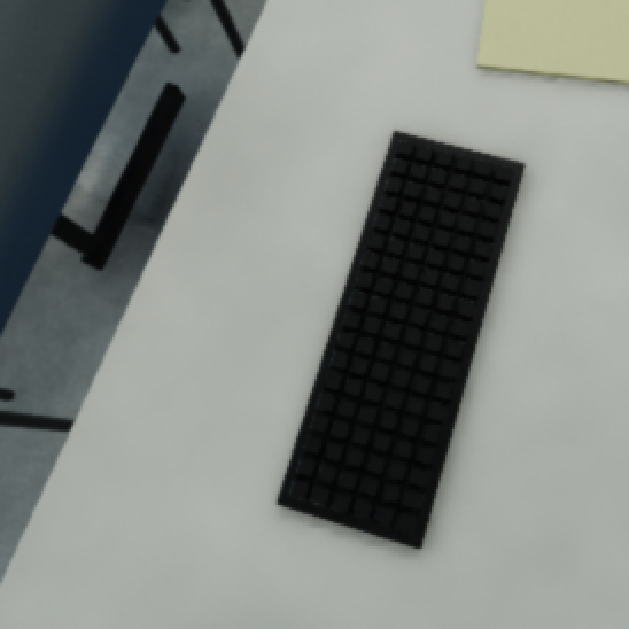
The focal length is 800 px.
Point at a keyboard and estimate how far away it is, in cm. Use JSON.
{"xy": [439, 276], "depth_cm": 72.2}
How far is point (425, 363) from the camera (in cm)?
70.1
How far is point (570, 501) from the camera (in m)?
0.69
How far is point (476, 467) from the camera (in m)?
0.70
